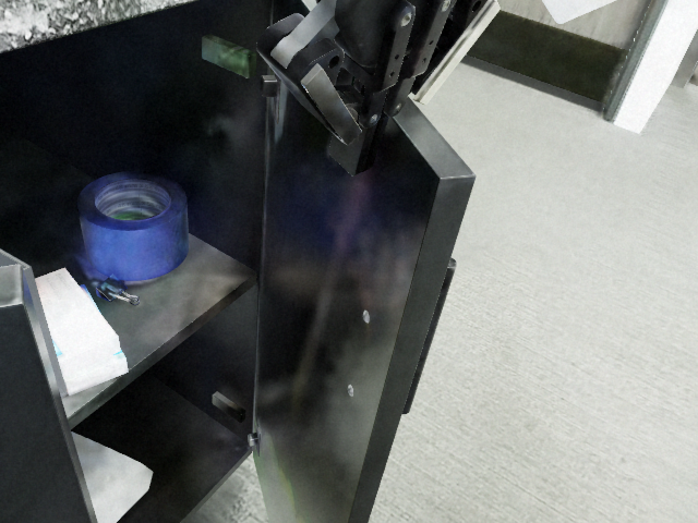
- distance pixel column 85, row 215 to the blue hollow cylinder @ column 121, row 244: 0.05 metres
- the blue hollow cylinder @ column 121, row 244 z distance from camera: 0.64 metres
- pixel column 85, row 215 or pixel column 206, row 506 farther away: Pixel column 206, row 506
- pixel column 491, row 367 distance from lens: 1.29 metres
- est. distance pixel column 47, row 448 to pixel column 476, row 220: 1.56 metres
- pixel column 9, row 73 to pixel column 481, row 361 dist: 1.00 metres
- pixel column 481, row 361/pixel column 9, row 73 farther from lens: Pixel column 481, row 361
